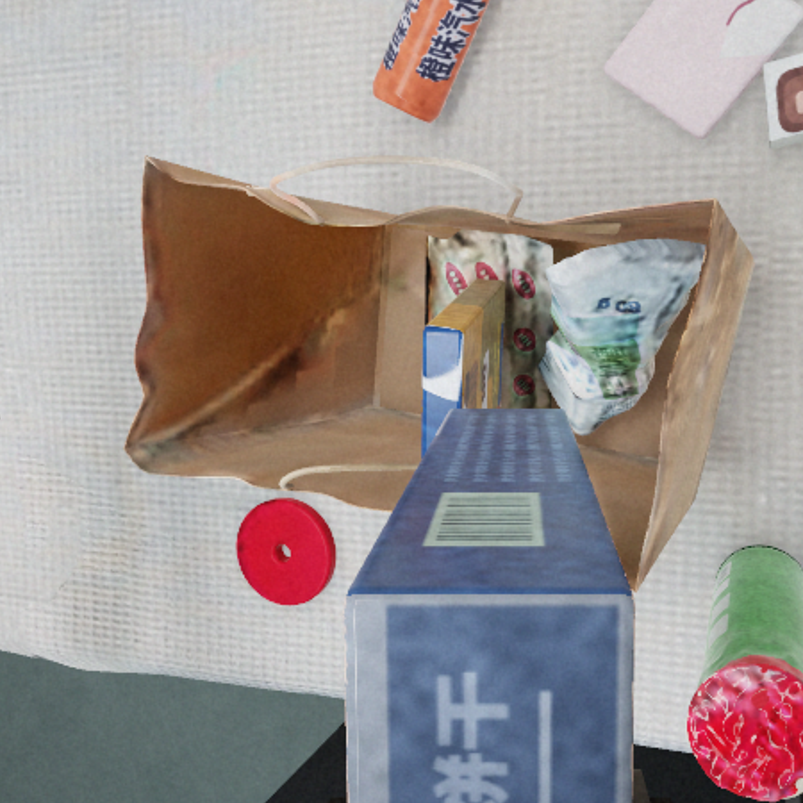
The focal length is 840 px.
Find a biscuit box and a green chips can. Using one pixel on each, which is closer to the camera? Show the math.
Biscuit box: at (538, 798), depth ≈ 13.3 cm
Green chips can: at (750, 662), depth ≈ 41.6 cm
Comparison: 13.3 < 41.6
Answer: biscuit box
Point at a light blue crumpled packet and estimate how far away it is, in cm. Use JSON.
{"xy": [641, 289], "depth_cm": 48.3}
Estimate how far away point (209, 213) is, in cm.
47.9
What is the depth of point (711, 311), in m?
0.411
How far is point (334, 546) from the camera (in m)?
0.708
